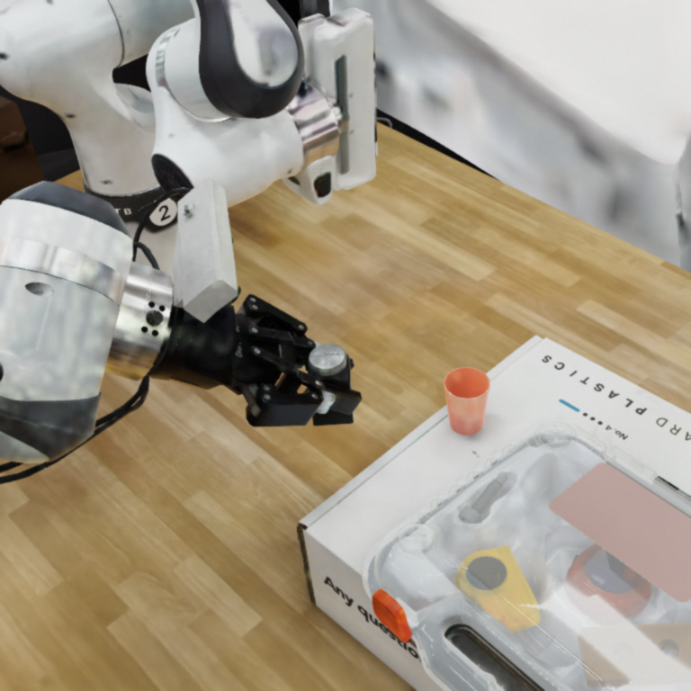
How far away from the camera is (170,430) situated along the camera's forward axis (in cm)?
115.0

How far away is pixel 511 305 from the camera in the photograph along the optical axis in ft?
4.142

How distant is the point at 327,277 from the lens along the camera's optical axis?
1.333 meters

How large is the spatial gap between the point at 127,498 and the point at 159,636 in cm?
17.5

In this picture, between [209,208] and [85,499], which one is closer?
[209,208]

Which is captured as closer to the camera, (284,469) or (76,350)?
(76,350)

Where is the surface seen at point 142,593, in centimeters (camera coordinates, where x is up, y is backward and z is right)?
(-23.2, -99.1, -19.0)

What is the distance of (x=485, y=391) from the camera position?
3.024ft

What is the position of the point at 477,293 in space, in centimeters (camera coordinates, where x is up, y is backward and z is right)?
(6.3, -128.4, 16.0)

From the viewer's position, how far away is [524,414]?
970mm

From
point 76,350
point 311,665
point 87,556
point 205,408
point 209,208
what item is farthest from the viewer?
point 205,408

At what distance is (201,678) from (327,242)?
642 millimetres

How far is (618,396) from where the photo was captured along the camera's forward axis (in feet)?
3.203

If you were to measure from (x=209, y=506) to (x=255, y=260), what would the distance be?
410 mm

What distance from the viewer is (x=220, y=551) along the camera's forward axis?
1.020 meters

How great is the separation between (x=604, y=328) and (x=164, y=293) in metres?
0.605

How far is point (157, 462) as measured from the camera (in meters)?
1.117
